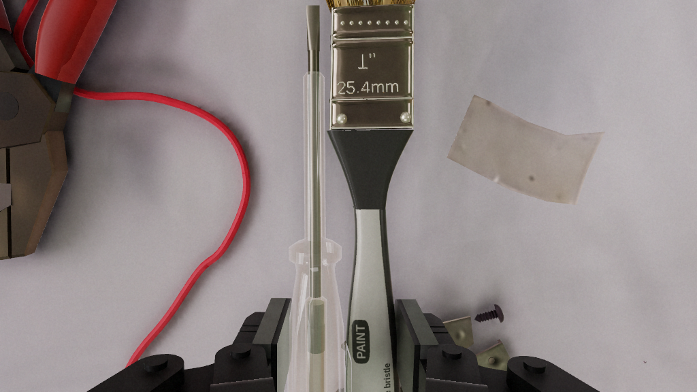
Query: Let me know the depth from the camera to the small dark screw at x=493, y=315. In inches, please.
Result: 7.0in.
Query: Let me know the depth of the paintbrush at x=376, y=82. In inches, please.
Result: 5.2in.
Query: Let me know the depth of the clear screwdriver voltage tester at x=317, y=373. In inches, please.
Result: 5.4in.
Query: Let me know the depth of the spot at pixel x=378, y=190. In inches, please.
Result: 5.5in.
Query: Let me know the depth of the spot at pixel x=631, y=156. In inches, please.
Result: 6.9in.
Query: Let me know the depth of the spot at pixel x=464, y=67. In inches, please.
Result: 6.7in.
